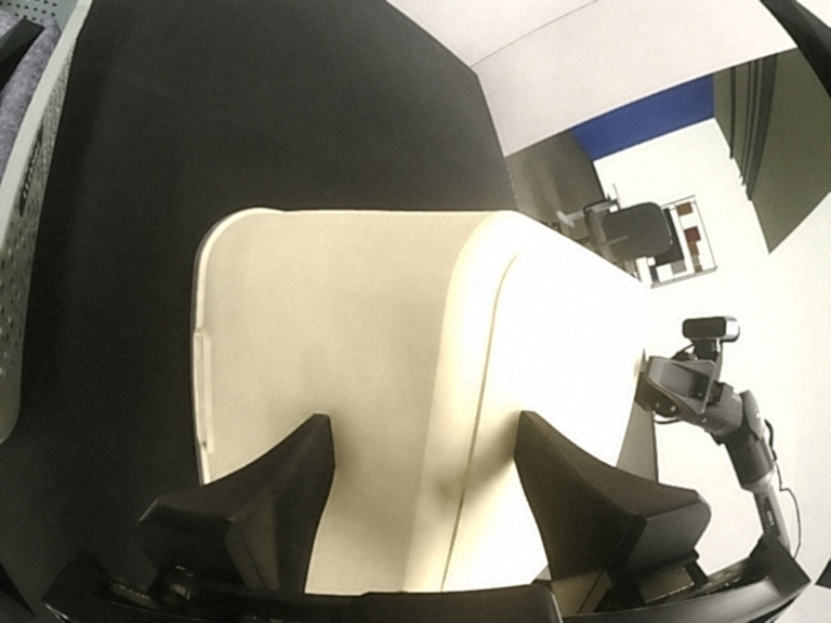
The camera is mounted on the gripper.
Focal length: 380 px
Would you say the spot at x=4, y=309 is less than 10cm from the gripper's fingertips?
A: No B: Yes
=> A
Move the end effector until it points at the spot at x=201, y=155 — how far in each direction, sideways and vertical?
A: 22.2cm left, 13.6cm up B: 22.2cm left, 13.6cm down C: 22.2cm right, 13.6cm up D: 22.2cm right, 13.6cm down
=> A
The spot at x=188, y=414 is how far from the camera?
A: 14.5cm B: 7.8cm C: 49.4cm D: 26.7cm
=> D
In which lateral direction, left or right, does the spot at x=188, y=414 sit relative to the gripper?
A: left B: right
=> A
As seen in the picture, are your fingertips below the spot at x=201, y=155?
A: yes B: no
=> A
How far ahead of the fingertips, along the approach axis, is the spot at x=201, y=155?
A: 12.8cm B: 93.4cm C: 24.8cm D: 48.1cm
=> C
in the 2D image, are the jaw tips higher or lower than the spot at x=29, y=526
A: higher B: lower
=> A
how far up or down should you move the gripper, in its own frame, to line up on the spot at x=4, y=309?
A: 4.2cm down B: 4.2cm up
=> B
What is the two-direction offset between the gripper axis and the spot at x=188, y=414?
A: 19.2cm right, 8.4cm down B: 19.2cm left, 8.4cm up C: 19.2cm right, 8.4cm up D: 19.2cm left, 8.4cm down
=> D
